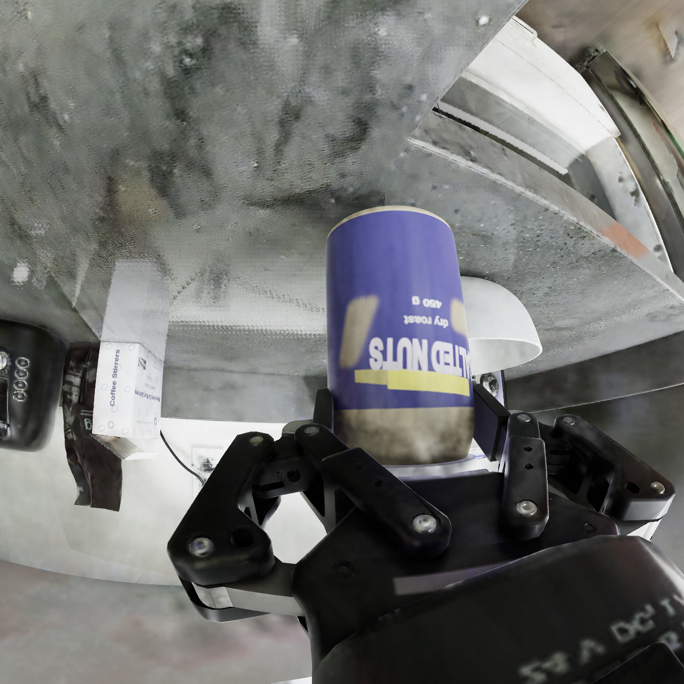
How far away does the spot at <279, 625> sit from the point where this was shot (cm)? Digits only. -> 45
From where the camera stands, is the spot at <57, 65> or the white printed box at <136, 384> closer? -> spot at <57, 65>
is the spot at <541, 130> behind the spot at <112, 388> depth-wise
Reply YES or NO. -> YES
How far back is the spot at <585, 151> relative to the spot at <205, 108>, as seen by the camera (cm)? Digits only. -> 50
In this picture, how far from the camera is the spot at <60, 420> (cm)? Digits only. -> 55
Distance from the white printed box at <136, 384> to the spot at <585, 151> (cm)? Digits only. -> 104
